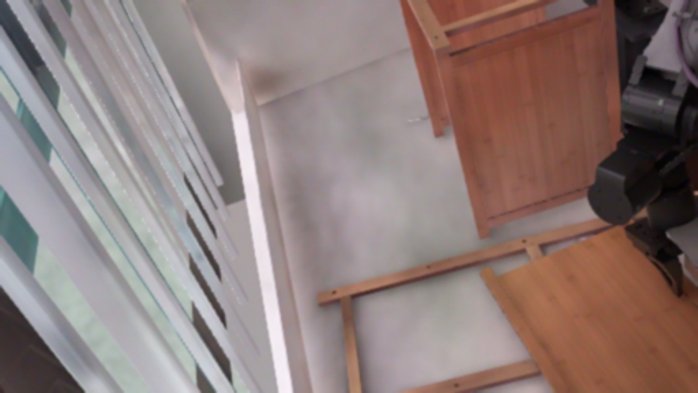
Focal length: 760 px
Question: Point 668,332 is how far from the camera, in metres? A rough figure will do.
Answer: 0.91

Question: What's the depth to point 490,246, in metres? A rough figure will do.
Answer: 1.12

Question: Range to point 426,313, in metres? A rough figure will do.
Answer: 1.06

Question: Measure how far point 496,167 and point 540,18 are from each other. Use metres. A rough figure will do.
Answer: 0.33

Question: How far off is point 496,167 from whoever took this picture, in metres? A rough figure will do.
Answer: 1.06

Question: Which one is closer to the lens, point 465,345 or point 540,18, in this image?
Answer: point 465,345

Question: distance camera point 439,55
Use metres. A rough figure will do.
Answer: 0.93

